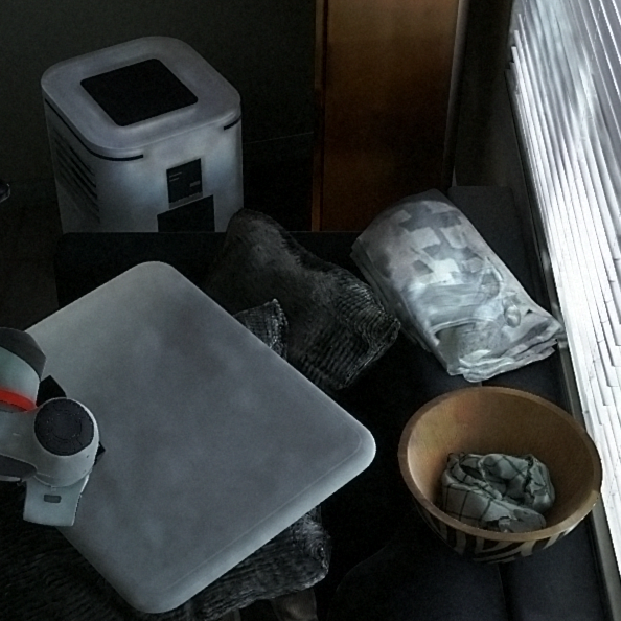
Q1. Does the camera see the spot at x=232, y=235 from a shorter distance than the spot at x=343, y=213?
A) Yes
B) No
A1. A) Yes

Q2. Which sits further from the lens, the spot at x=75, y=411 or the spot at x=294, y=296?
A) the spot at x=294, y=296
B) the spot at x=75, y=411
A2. A) the spot at x=294, y=296

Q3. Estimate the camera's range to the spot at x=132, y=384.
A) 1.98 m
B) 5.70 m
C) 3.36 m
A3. A) 1.98 m

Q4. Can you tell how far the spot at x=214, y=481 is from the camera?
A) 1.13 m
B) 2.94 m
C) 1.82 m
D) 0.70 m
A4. C) 1.82 m

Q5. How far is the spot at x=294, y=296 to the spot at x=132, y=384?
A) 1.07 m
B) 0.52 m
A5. B) 0.52 m

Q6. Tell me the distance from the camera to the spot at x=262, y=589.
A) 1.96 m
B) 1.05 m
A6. A) 1.96 m

